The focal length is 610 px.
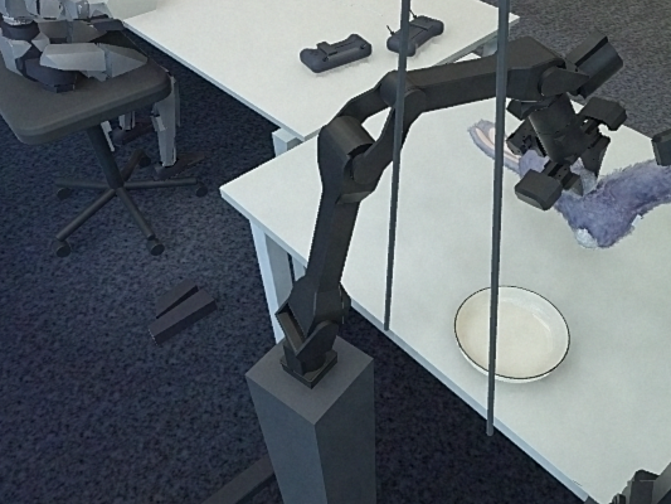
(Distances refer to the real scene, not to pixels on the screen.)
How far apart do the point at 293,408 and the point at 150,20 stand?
4.218 ft

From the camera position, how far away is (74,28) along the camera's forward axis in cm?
199.6

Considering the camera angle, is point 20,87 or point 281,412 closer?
point 281,412

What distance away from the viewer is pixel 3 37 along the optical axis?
1.79 m

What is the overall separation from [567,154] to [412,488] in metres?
1.05

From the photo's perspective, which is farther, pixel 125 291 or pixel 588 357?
pixel 125 291

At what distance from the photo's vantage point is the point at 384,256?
109.4cm

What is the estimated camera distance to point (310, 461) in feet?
3.29

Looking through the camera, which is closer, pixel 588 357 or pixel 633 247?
pixel 588 357

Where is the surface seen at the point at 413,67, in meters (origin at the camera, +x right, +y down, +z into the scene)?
(0.197, -0.463, 1.517)

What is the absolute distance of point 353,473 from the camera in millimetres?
1131

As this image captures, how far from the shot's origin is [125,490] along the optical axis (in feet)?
5.27

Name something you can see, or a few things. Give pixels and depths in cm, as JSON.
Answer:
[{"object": "dark controller", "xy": [353, 45], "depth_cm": 153.2}]

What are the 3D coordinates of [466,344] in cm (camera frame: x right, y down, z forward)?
(20.7, 14.6, 94.2)

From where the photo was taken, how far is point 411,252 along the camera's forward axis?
1.10 metres

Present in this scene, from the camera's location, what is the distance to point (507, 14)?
318 millimetres

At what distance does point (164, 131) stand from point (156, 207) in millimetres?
345

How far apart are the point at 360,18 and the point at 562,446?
1303 millimetres
